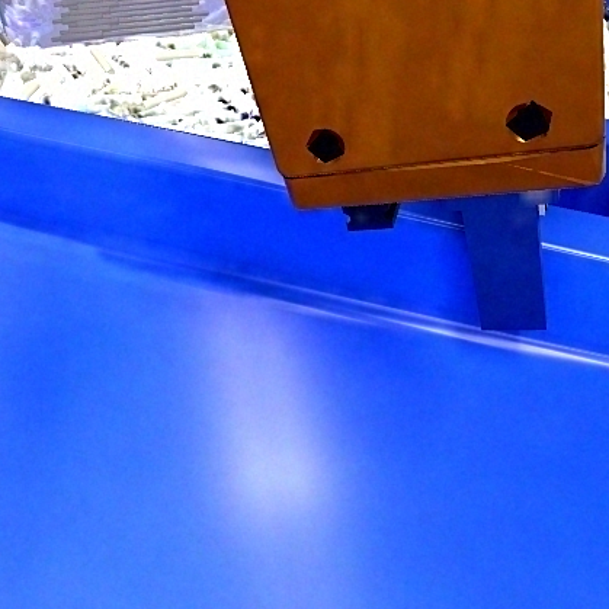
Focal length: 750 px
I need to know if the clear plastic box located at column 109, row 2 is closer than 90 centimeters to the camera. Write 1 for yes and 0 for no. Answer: 1
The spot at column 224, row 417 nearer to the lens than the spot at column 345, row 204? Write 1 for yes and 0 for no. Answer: 0
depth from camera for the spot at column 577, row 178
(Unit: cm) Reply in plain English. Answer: I'd say 10.0 centimeters.
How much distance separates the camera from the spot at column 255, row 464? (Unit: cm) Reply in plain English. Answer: 19.9 centimeters from the camera.
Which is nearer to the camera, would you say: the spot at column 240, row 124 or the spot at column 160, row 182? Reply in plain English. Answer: Going with the spot at column 160, row 182.
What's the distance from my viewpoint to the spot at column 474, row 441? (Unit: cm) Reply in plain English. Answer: 20.5 centimeters from the camera.
